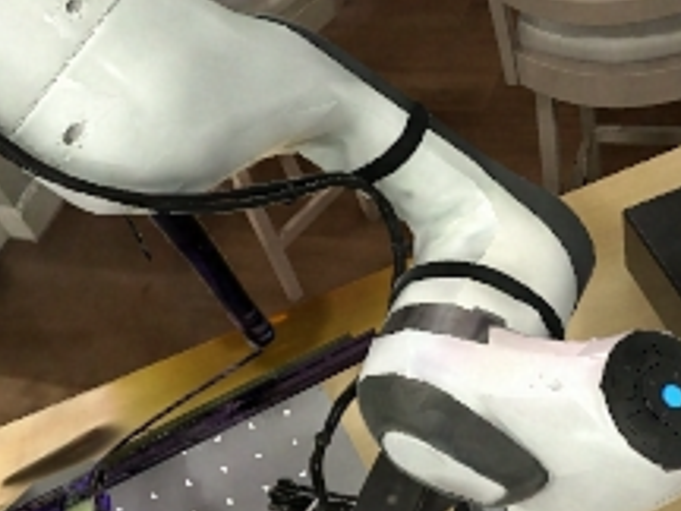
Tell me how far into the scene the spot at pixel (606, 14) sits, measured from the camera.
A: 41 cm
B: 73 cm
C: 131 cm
C

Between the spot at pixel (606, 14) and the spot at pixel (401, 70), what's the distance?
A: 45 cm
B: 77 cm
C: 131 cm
C

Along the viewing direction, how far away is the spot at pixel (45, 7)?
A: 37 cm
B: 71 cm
A

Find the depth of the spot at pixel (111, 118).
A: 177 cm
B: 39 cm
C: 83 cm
B

